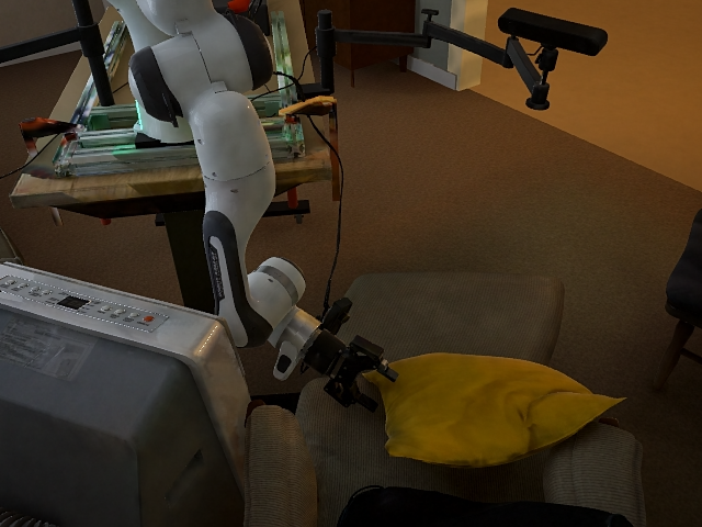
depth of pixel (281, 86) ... 1.55 meters
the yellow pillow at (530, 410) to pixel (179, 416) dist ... 0.57 meters
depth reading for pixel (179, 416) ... 0.94 meters
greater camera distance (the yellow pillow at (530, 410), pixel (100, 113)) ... pixel (100, 113)
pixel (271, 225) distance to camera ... 2.68 meters
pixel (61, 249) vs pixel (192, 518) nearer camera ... pixel (192, 518)
